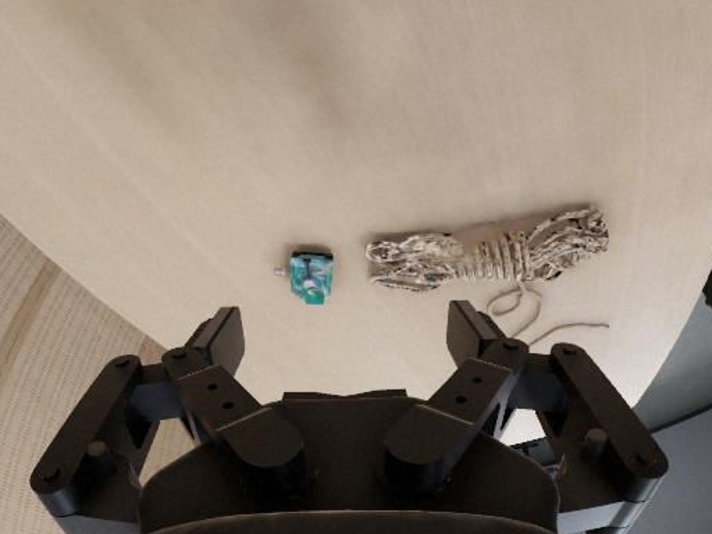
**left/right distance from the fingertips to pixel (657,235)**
right: 303 mm

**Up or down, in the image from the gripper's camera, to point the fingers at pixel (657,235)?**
up

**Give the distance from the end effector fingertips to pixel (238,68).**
158 mm

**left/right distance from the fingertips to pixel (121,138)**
left: 158 mm

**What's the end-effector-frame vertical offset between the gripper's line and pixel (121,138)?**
up: 92 mm

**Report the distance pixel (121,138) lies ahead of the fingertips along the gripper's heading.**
99 mm

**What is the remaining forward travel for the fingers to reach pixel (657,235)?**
128 mm

